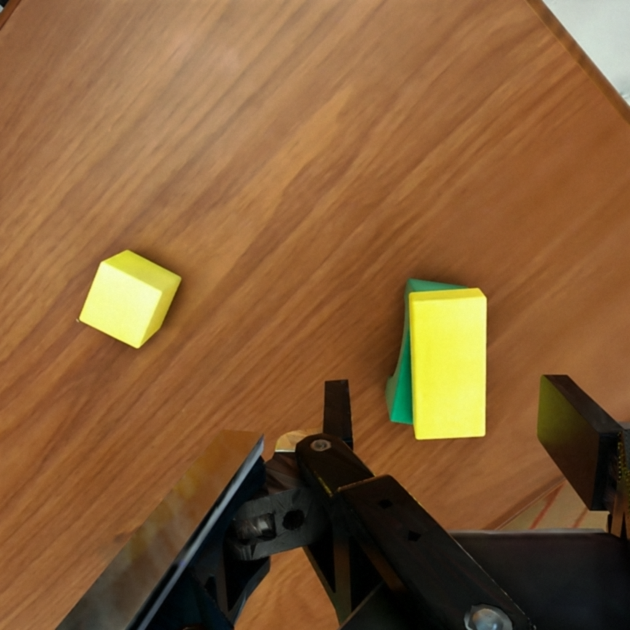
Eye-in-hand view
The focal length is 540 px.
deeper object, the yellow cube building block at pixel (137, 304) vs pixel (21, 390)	pixel (21, 390)
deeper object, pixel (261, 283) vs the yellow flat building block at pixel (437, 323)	pixel (261, 283)
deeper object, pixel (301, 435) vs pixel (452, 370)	pixel (452, 370)
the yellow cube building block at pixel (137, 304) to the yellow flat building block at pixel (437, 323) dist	12.5 centimetres
